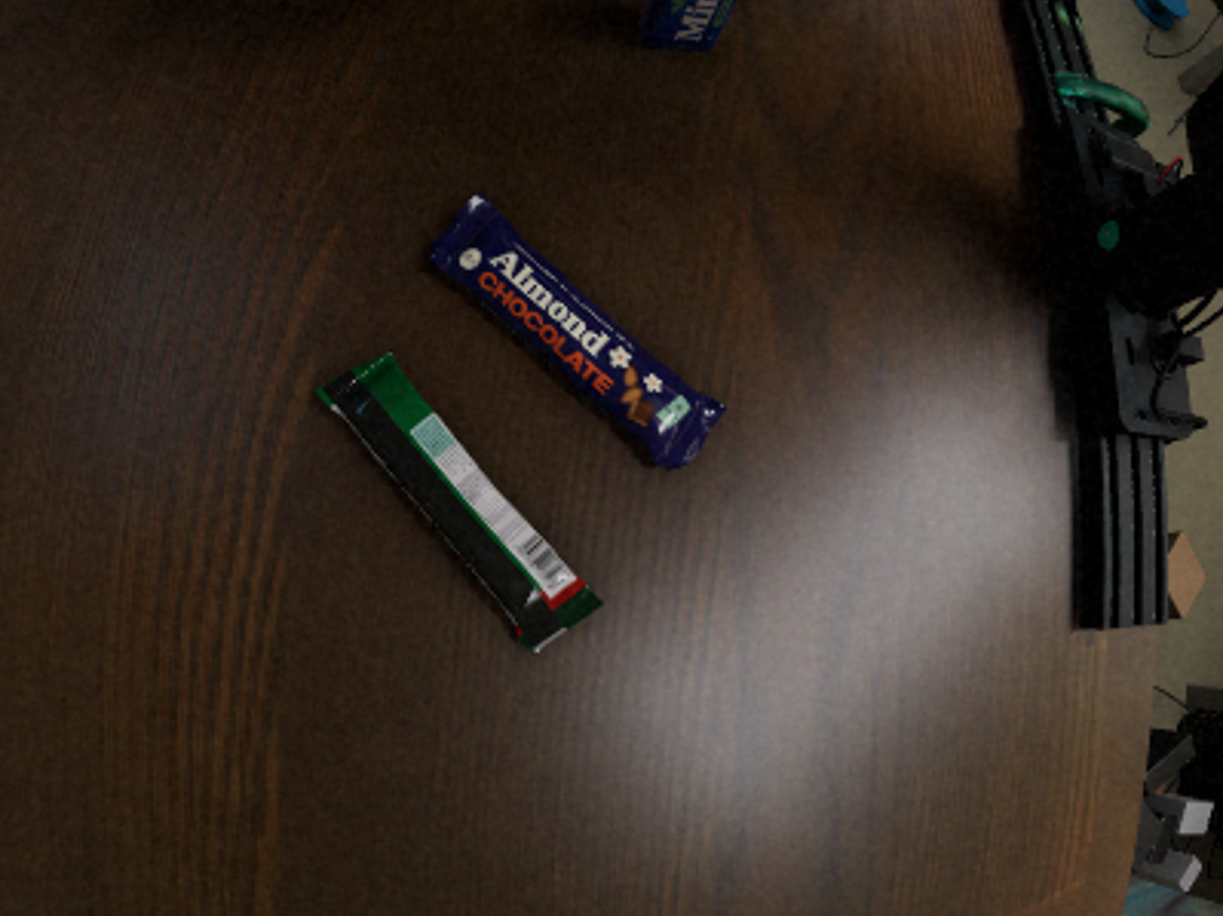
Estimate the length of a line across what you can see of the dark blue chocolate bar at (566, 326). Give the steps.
Physical size ≈ 14.1 cm
Endpoints: (451, 224), (701, 445)
Apparent size = sqrt((701 - 451)^2 + (445 - 224)^2) = 334 px
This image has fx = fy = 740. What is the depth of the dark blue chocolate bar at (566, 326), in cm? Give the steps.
Distance from the camera = focal length * physical size / apparent size = 740 * 14.1 / 334 = 31.2 cm
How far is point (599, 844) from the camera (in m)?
0.268
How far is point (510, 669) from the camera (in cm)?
27.7
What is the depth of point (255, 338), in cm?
27.9
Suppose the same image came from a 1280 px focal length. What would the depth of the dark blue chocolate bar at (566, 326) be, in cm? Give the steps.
Distance from the camera = focal length * physical size / apparent size = 1280 * 14.1 / 334 = 54.0 cm
